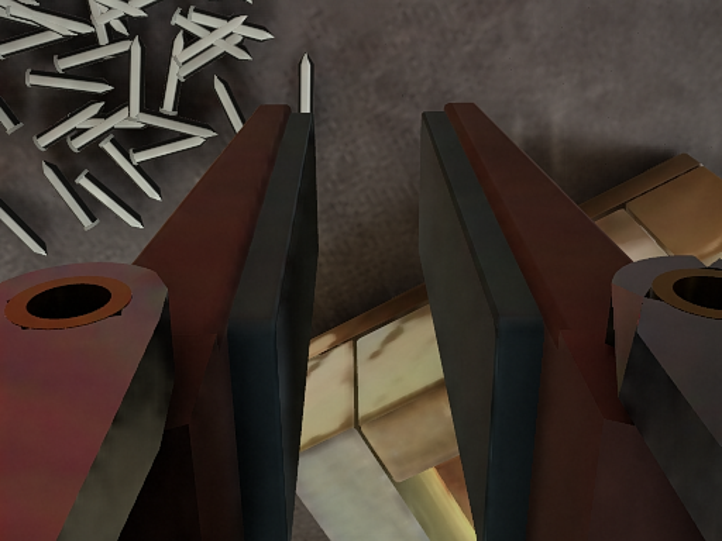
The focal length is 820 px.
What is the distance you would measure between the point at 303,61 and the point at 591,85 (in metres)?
0.050

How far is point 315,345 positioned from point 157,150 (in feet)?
0.152

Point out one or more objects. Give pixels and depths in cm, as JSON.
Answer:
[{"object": "small silver nail", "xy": [305, 64], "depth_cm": 13.7}]

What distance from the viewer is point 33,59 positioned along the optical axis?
139mm

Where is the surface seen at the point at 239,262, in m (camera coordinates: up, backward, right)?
(0.001, -0.058, -0.009)

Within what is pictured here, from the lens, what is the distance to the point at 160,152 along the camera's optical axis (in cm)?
14.1

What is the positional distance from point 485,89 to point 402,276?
0.038 metres

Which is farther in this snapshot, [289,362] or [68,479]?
[289,362]

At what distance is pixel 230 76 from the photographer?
14.0 centimetres

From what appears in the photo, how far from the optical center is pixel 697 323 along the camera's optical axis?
3.8cm

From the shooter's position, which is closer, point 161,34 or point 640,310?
point 640,310

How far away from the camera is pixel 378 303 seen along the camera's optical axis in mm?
158

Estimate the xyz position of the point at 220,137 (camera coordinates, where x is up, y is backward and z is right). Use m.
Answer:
(0.024, -0.144, -0.025)

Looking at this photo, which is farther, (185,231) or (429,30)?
(429,30)

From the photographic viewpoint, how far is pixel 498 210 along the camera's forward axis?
68mm

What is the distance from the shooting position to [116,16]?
132 millimetres

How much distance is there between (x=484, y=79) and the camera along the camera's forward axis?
141 mm
